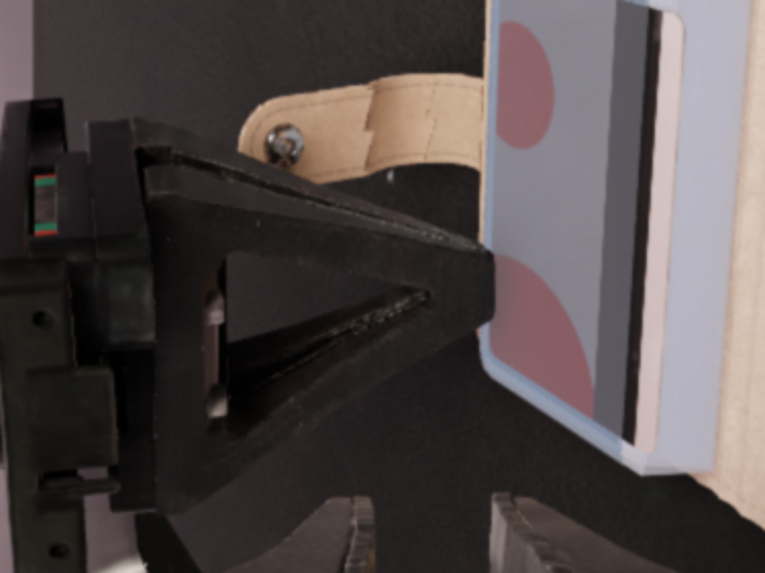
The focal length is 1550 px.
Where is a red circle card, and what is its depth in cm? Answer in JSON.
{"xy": [666, 27], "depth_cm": 27.4}
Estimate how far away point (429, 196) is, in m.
0.380
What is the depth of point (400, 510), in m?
0.414
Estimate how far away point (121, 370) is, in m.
0.325
